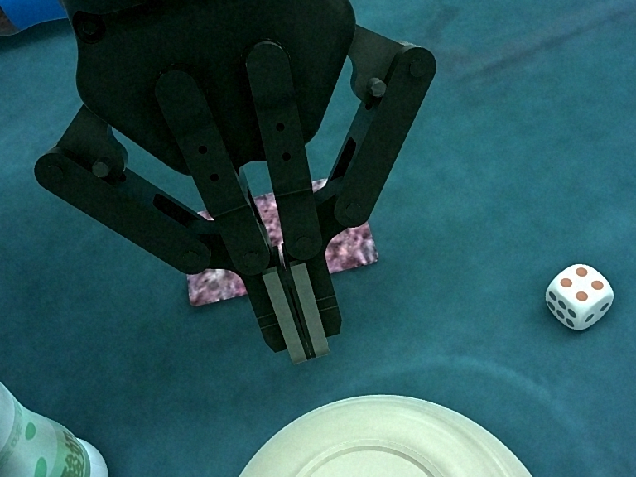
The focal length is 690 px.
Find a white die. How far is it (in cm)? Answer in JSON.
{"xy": [565, 300], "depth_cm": 25.1}
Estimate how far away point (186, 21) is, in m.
0.194
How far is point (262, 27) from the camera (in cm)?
19.6
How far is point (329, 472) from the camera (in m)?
0.188
